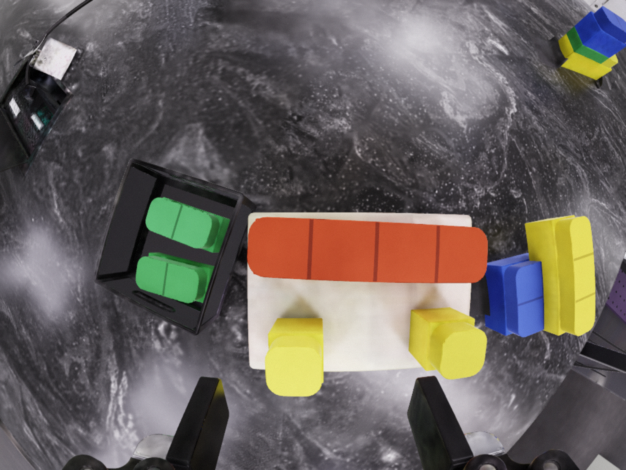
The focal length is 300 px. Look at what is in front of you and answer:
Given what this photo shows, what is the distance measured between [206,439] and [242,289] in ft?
0.618

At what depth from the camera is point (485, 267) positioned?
0.456 feet

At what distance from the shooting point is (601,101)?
0.839ft

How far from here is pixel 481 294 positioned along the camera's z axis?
248 mm

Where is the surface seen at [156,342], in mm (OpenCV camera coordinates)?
(-155, 106, 256)

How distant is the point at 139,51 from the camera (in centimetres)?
27.0

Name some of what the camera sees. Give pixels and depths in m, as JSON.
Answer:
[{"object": "small yellow toy brick", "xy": [282, 369], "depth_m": 0.139}, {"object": "red toy brick", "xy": [369, 254], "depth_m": 0.141}, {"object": "green toy brick", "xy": [178, 270], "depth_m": 0.219}, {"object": "blue toy brick", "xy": [512, 287], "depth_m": 0.202}]

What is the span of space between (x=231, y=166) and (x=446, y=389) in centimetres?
29.8

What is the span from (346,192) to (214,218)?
4.48 inches

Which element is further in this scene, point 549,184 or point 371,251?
point 549,184

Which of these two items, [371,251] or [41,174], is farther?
[41,174]

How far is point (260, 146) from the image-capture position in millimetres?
261

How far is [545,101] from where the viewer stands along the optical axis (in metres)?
0.257

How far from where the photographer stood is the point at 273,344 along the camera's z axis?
14.6 cm

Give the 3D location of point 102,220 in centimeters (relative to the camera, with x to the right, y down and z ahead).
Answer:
(-22.3, -1.6, 26.2)

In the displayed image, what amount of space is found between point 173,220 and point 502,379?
1.159 ft

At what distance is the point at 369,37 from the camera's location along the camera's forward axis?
0.264 m

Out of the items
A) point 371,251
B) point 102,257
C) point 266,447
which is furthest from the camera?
point 266,447
